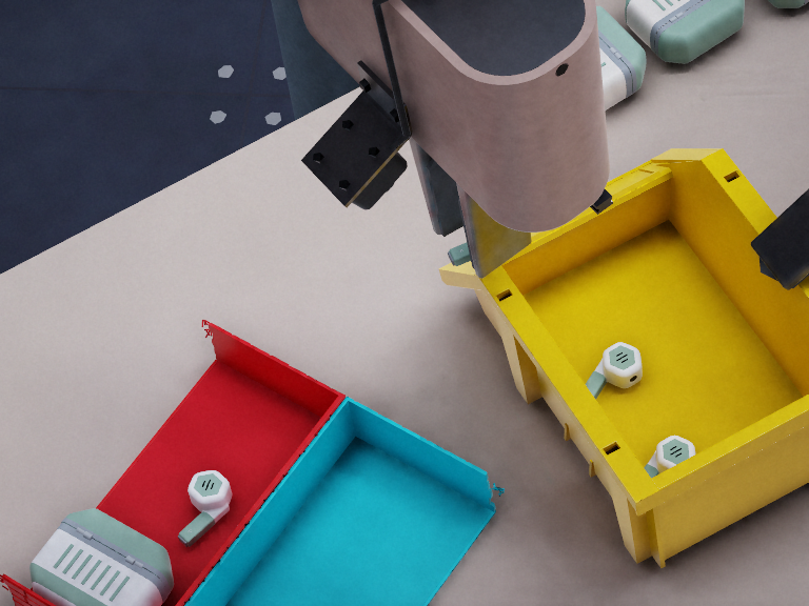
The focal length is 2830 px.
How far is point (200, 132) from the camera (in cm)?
230.0
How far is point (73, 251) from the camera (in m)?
1.266
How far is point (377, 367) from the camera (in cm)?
121.3
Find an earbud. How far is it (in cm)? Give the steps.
Location: (204, 485)
Edges: (200, 537), (214, 470)
Size in the image = √((214 − 200)² + (537 − 470)²) = 68 px
True size ≈ 2.8 cm
Distance from the camera = focal length × true size / size in the image = 2830 × 2.8 / 68 = 116.5 cm
